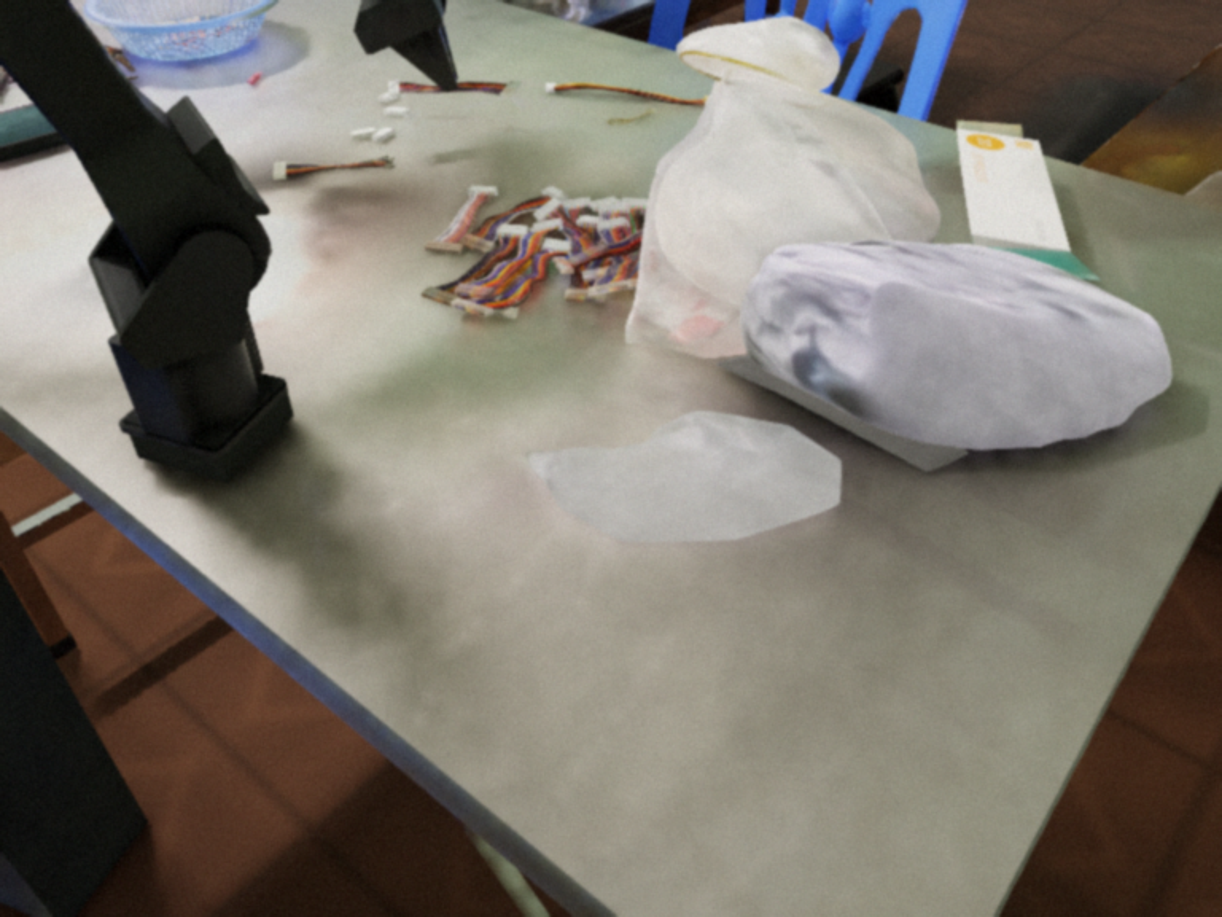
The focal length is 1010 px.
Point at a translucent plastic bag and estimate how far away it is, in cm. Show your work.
Pixel: (732, 497)
Edges: (568, 510), (825, 449)
Size in pixels = sqrt((825 - 568)^2 + (510 - 449)^2) = 264 px
True size ≈ 14.4 cm
Depth = focal length * true size / size in pixels = 1010 * 14.4 / 264 = 55.1 cm
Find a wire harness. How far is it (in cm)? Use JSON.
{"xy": [494, 258], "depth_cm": 70.9}
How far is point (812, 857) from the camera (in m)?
0.381
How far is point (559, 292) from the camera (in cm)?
68.2
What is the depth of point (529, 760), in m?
0.412
